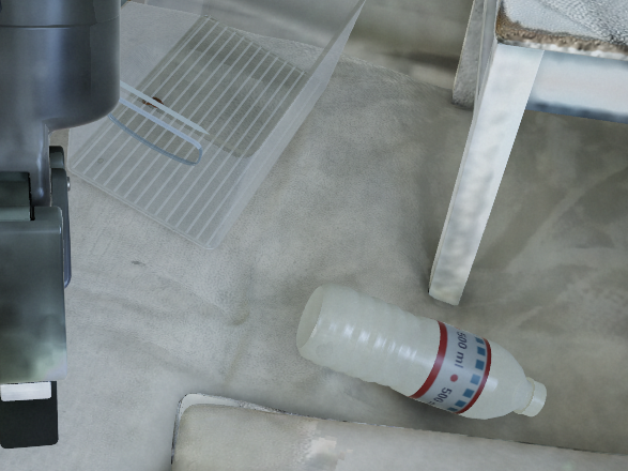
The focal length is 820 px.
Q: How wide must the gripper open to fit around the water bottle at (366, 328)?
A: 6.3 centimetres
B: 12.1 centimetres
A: A: 6.3 centimetres
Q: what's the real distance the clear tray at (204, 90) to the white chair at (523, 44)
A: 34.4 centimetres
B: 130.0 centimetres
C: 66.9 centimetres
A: A: 34.4 centimetres
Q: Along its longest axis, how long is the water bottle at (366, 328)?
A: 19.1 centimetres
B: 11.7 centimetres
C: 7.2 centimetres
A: A: 19.1 centimetres
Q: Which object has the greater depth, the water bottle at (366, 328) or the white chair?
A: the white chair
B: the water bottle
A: B: the water bottle
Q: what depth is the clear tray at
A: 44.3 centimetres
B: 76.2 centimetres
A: B: 76.2 centimetres
